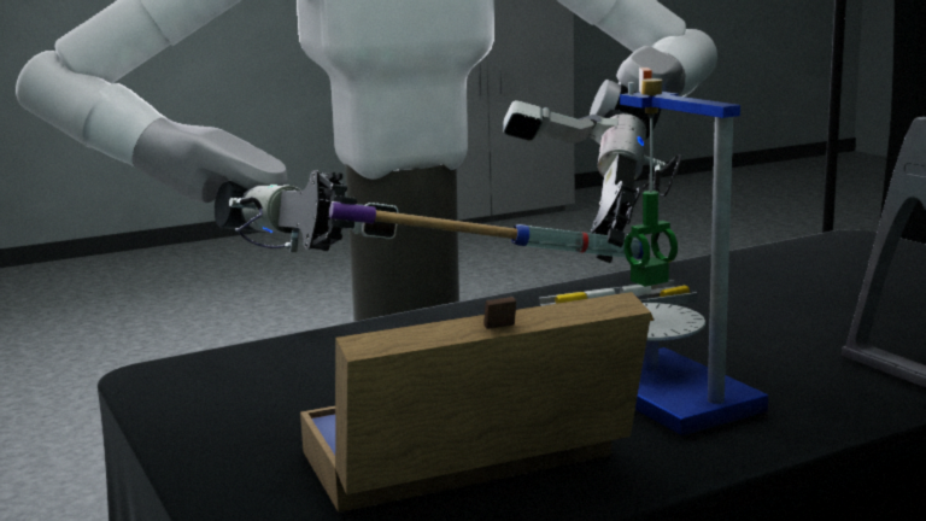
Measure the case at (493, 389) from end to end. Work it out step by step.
Real size ≈ 30.9 cm
Endpoints: (301, 430), (643, 358)
Size in the image = √((643 − 301)² + (430 − 358)²) = 349 px
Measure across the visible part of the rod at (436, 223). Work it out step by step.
Real size ≈ 21.9 cm
Endpoints: (329, 209), (516, 234)
Size in the image = √((516 − 329)² + (234 − 209)²) = 189 px
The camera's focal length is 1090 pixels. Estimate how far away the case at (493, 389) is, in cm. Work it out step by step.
Depth = focal length × real size / size in the image = 1090 × 30.9 / 349 = 96.5 cm
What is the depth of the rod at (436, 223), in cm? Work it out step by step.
Depth = focal length × real size / size in the image = 1090 × 21.9 / 189 = 126.3 cm
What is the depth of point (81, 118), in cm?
139.8
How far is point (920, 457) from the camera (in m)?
1.039
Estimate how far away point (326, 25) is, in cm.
149.2
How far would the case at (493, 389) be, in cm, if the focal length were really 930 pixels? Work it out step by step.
Depth = focal length × real size / size in the image = 930 × 30.9 / 349 = 82.3 cm
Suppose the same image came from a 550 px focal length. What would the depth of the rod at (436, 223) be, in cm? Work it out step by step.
Depth = focal length × real size / size in the image = 550 × 21.9 / 189 = 63.7 cm
